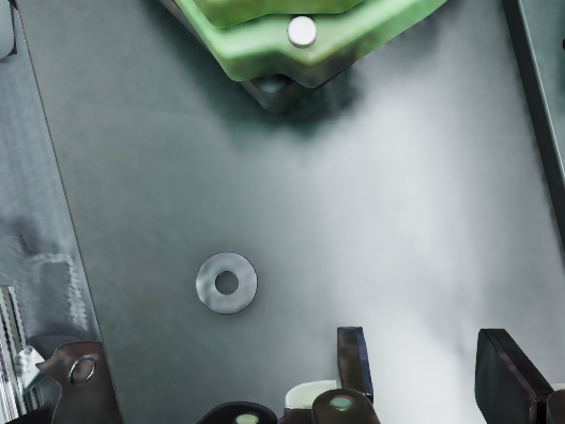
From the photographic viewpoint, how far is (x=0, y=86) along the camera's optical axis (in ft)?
3.528

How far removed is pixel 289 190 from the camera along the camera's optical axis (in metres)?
0.189

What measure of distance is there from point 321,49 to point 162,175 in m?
0.072

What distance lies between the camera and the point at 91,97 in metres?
0.194

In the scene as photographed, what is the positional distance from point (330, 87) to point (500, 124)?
0.055 metres

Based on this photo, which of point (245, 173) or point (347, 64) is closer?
point (347, 64)

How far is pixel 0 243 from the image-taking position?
1.060 meters

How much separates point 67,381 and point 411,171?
88.3 centimetres

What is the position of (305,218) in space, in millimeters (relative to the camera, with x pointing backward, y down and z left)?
(-188, 2, -7)

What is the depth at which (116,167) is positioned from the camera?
19.3 cm

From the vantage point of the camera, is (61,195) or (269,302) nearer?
(269,302)

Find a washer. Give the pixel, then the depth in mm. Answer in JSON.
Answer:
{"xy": [245, 293], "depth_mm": 185}

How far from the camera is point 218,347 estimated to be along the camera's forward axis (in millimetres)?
188

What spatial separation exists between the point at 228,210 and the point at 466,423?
98 millimetres

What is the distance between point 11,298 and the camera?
103.1 cm

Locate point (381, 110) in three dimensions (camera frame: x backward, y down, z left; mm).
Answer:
(-189, -32, -31)

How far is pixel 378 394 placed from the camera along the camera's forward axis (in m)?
0.184

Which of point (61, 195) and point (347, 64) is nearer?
point (347, 64)
